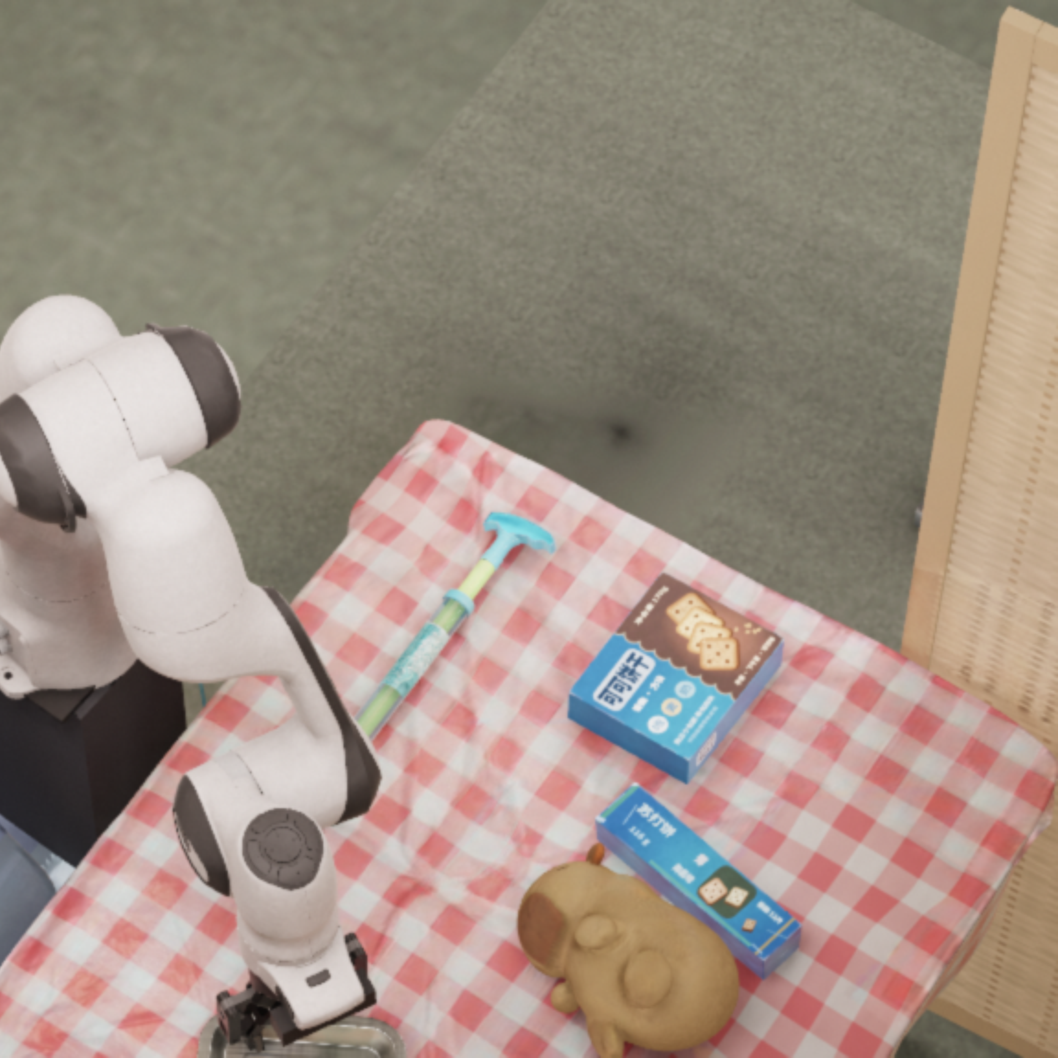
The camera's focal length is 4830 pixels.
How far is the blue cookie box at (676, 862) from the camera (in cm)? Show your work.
Physical span ≈ 21.3 cm
Endpoints: (610, 805), (787, 957)
Apparent span = √((787 - 610)² + (957 - 805)²) = 233 px
Distance = focal length · physical span / apparent span = 4830 · 21.3 / 233 = 441.5 cm
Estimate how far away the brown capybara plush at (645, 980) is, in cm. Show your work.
Physical span ≈ 20.7 cm
Endpoints: (545, 872), (702, 1042)
Apparent span = √((702 - 545)² + (1042 - 872)²) = 231 px
Distance = focal length · physical span / apparent span = 4830 · 20.7 / 231 = 432.8 cm
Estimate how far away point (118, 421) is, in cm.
390.8
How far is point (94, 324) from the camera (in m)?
4.002
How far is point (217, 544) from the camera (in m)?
3.921
